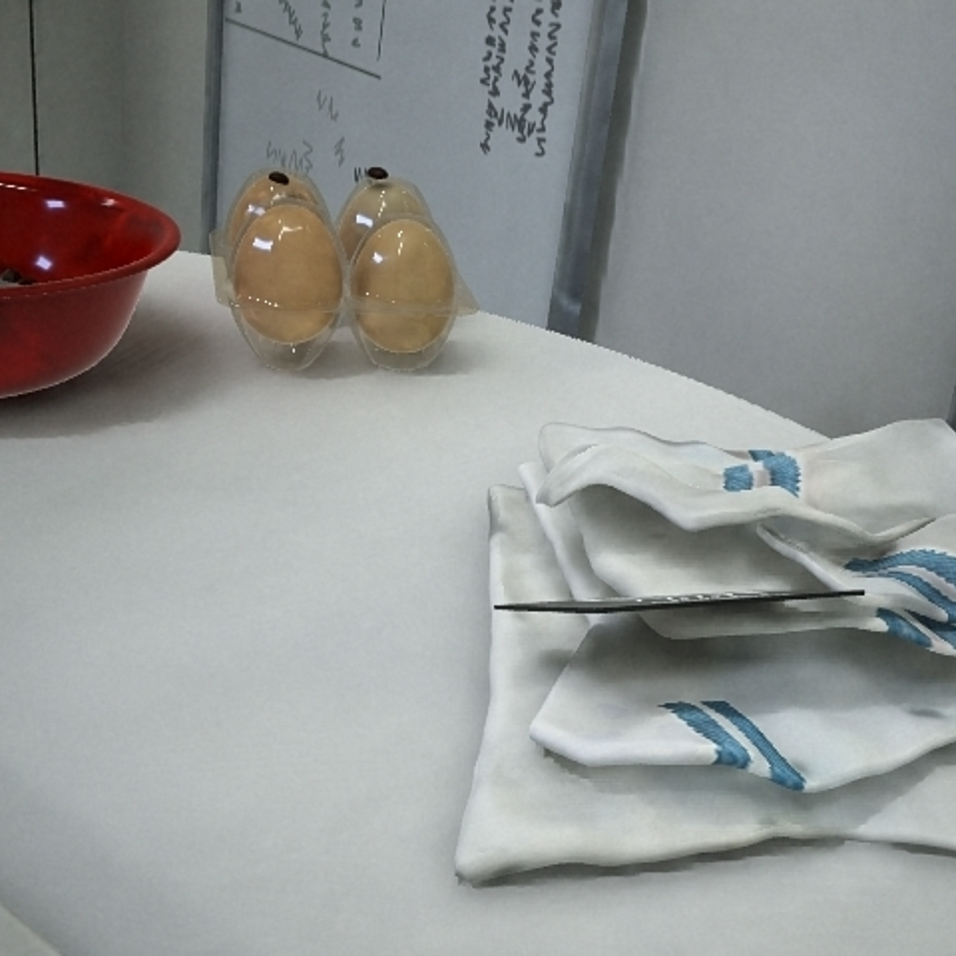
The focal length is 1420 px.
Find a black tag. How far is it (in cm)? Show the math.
Pixel: (574, 608)
Edge pixels: (507, 610), (864, 593)
Size in pixels = √((864 - 507)² + (610 - 593)²) = 357 px
Actual size ≈ 8.5 cm
Depth = focal length · actual size / size in pixels = 1420 · 8.5 / 357 = 33.8 cm
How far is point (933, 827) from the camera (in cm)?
33.3
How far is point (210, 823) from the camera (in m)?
0.311
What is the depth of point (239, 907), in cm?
28.9
